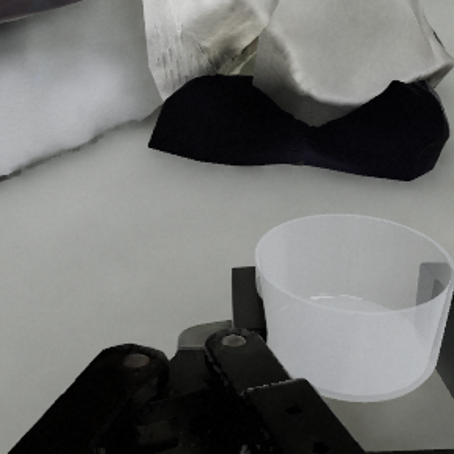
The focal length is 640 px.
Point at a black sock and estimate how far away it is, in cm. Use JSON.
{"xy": [416, 139], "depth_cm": 28.4}
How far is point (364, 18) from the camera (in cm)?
29.9
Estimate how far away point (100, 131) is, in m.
0.36
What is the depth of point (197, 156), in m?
0.34
